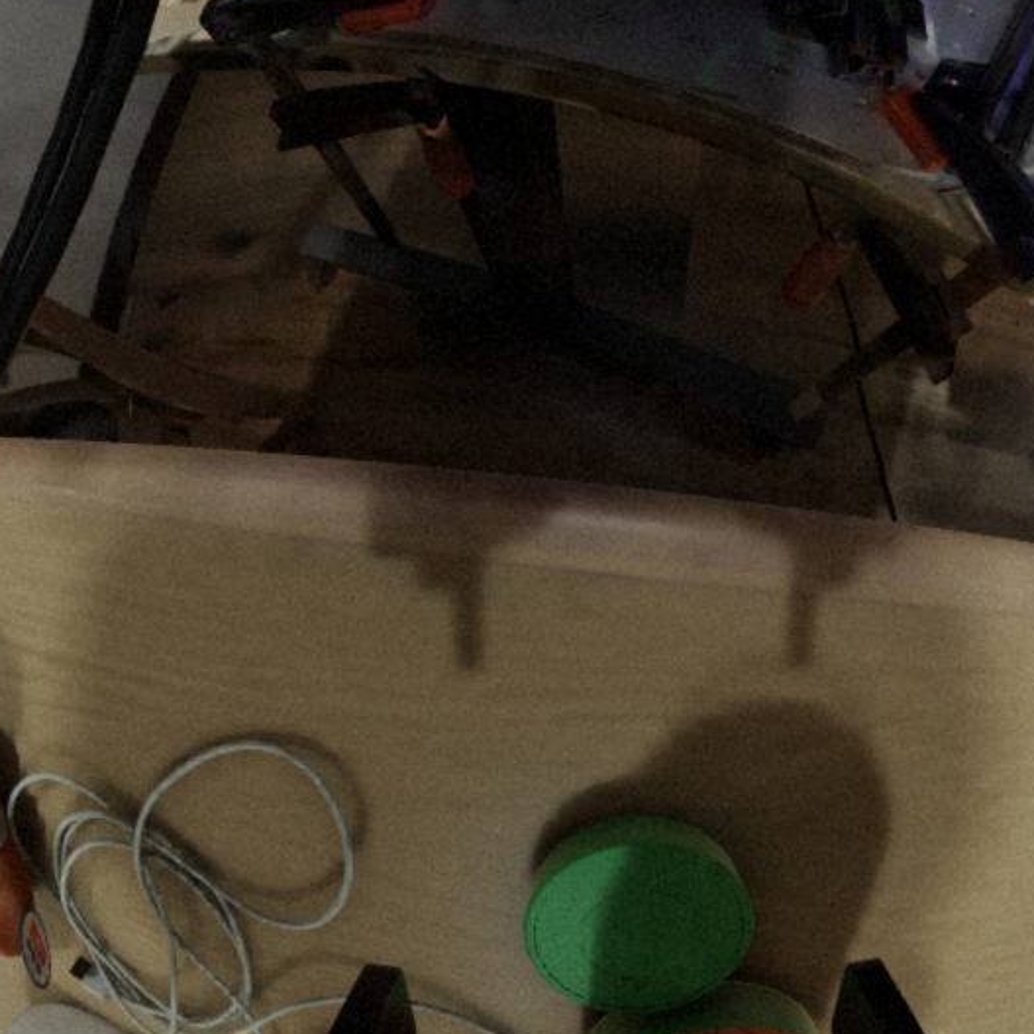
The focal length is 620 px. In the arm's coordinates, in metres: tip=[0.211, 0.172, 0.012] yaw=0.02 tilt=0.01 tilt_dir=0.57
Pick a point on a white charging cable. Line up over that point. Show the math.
White charging cable: at (134, 828)
Where the gripper would land: (616, 861)
Gap right in the image ≈ -0.180 m
Gap up in the image ≈ -0.017 m (measured parallel to the ground, though from here the point appears above the landing spot)
Image right, in the arm's axes = (cos(yaw), sin(yaw)) = (cos(0.02), sin(0.02)) = (1.000, 0.020)
Image up, in the arm's axes = (-sin(yaw), cos(yaw)) = (-0.020, 1.000)
Move = gap right × image right + gap up × image up = -0.180 × (1.000, 0.020) + (-0.017) × (-0.020, 1.000) = (-0.180, -0.021) m
Goal = tip + move = (0.211, 0.172) + (-0.180, -0.021) = (0.031, 0.151) m
Distance to move = √((-0.180)² + (-0.021)²) = 0.181 m
Already lined up (within 0.02 m)? 0.181 ≥ 0.02, so no
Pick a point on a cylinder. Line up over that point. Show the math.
Cylinder: at (595, 901)
Where the gripper would land: (616, 861)
Gap right in the image ≈ -0.006 m
Gap up in the image ≈ -0.014 m
Image right, in the arm's axes = (cos(yaw), sin(yaw)) = (cos(0.02), sin(0.02)) = (1.000, 0.020)
Image up, in the arm's axes = (-sin(yaw), cos(yaw)) = (-0.020, 1.000)
Move = gap right × image right + gap up × image up = -0.006 × (1.000, 0.020) + (-0.014) × (-0.020, 1.000) = (-0.006, -0.014) m
Goal = tip + move = (0.211, 0.172) + (-0.006, -0.014) = (0.205, 0.158) m
Distance to move = √((-0.006)² + (-0.014)²) = 0.015 m
Already lined up (within 0.02 m)? 0.015 < 0.02, so yes
